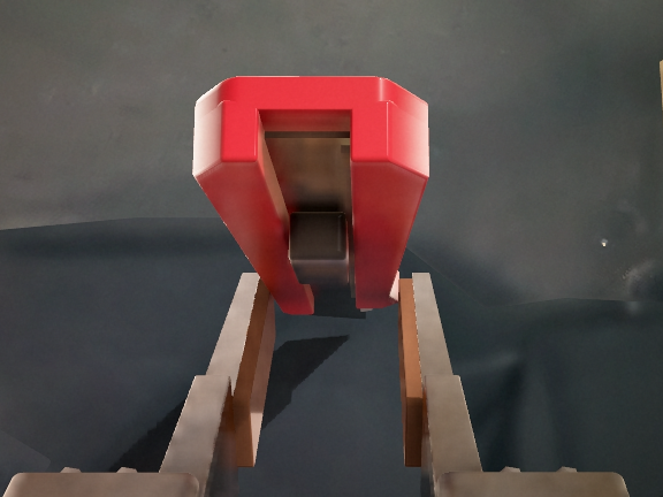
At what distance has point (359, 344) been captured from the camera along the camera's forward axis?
11.24 inches

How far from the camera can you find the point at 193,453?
0.148 meters

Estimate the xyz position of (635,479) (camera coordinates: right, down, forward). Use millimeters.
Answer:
(98, 74, 307)

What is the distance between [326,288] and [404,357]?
0.047m

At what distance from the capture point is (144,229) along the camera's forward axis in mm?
278

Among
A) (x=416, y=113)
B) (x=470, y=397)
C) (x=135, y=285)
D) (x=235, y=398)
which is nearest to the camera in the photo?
(x=416, y=113)

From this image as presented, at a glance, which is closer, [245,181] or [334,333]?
[245,181]

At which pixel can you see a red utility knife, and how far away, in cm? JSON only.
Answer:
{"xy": [330, 201], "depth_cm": 14.8}

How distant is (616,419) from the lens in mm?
306

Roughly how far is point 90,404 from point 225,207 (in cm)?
14.9

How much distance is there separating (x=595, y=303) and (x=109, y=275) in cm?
15.4

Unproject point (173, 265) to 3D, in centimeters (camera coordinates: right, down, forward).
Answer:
(-4.5, 0.5, 27.6)

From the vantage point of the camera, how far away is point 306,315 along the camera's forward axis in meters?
0.283

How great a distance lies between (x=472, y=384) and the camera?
11.59 inches

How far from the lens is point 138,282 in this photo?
0.890 feet

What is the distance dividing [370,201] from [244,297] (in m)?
0.080

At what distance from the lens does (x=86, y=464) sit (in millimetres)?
263

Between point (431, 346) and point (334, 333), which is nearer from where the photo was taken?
point (431, 346)
